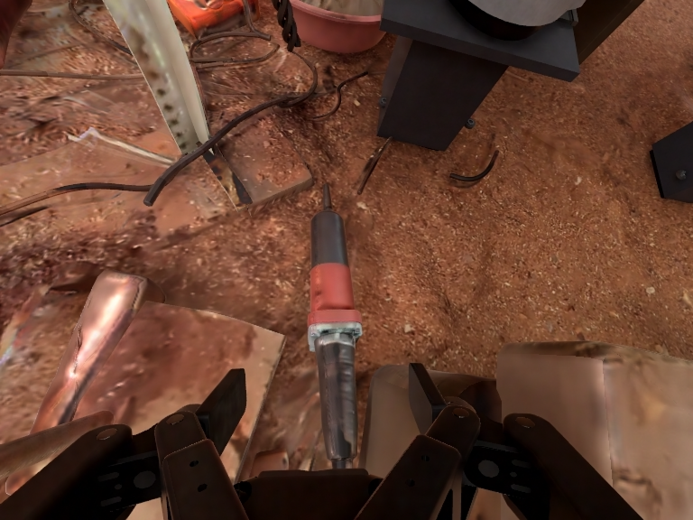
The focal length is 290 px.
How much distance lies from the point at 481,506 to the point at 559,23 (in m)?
0.492

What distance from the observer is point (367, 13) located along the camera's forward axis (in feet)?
1.801

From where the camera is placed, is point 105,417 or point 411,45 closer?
point 105,417

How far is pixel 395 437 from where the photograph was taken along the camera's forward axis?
0.738ft

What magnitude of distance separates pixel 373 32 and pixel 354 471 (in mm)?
664

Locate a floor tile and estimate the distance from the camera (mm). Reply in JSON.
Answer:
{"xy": [268, 144], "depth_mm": 461}

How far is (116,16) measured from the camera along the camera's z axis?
0.794 ft

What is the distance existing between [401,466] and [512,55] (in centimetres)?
40.5

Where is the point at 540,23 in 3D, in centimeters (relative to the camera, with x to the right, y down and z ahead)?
(20.0, -24.2, 29.8)

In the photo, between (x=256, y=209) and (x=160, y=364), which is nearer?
(x=160, y=364)

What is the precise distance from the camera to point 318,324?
31.0cm

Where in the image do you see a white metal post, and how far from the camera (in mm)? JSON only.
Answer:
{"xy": [149, 47], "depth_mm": 277}

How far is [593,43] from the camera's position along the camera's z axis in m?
0.641

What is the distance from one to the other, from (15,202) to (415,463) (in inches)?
18.87

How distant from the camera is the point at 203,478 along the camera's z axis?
0.226 feet

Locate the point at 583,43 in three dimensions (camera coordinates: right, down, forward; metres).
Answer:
(0.535, -0.488, 0.654)

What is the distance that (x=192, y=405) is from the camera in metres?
0.112

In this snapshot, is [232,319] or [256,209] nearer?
[232,319]

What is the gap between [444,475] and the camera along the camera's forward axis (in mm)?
69
